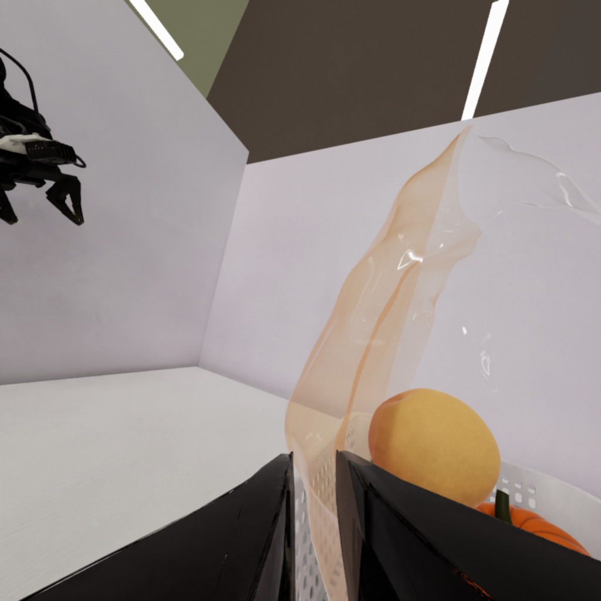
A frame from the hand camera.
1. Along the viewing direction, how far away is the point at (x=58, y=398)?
427 mm.
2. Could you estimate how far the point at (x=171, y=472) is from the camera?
293 mm.
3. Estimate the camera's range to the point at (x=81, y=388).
487 mm.
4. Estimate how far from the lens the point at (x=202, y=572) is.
18 mm.
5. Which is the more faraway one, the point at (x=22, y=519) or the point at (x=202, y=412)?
The point at (x=202, y=412).
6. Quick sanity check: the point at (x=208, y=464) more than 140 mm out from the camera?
Yep.
